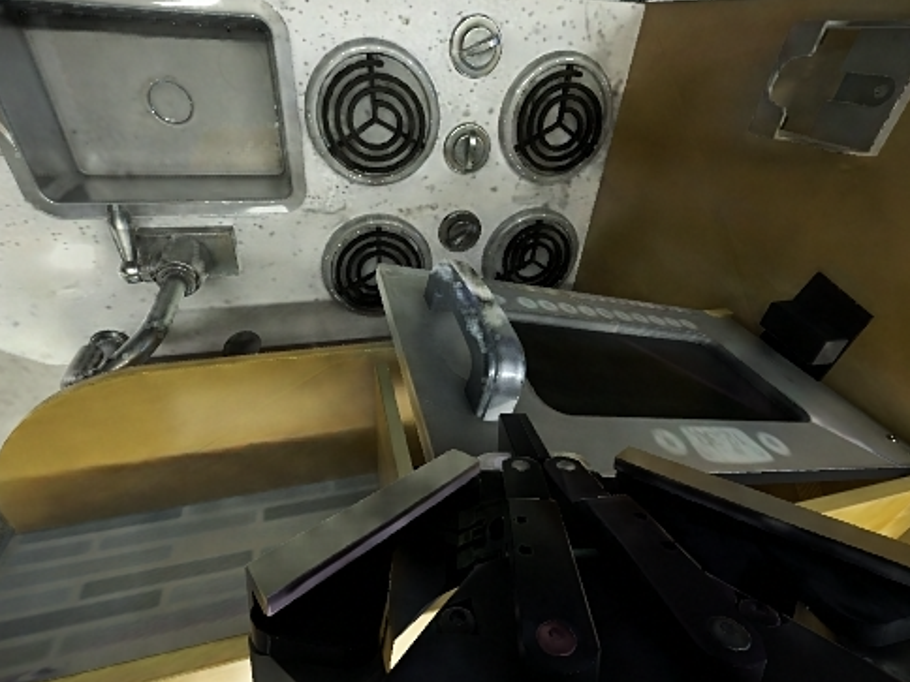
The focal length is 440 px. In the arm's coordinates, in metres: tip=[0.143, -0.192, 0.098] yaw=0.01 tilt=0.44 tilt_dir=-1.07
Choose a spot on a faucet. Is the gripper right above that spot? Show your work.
Faucet: pixel (147, 337)
Spot straight below the gripper: (494, 400)
Gap right in the picture ≈ -0.203 m
Gap up in the picture ≈ -0.081 m (as if seen from straight overhead; perspective puts the point's pixel above the landing spot)
Picture right, in the arm's axes = (cos(yaw), sin(yaw)) = (cos(0.01), sin(0.01)) = (1.000, 0.010)
Picture up, in the arm's axes = (-sin(yaw), cos(yaw)) = (-0.010, 1.000)
Move = gap right × picture right + gap up × picture up = -0.203 × (1.000, 0.010) + (-0.081) × (-0.010, 1.000) = (-0.202, -0.083) m
Target = tip + move = (0.143, -0.192) + (-0.202, -0.083) = (-0.059, -0.275) m
Length of the move = √((-0.202)² + (-0.083)²) = 0.218 m
Lined up (within 0.02 m)? 0.218 ≥ 0.02, so no
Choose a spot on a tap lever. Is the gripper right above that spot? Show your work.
Tap lever: pixel (117, 224)
Spot straight below the gripper: (494, 400)
Gap right in the picture ≈ -0.248 m
Gap up in the picture ≈ -0.039 m (as if seen from straight overhead; perspective puts the point's pixel above the landing spot)
Picture right, in the arm's axes = (cos(yaw), sin(yaw)) = (cos(0.01), sin(0.01)) = (1.000, 0.010)
Picture up, in the arm's axes = (-sin(yaw), cos(yaw)) = (-0.010, 1.000)
Move = gap right × picture right + gap up × picture up = -0.248 × (1.000, 0.010) + (-0.039) × (-0.010, 1.000) = (-0.248, -0.041) m
Target = tip + move = (0.143, -0.192) + (-0.248, -0.041) = (-0.105, -0.233) m
Length of the move = √((-0.248)² + (-0.041)²) = 0.251 m
Lined up (within 0.02 m)? 0.251 ≥ 0.02, so no
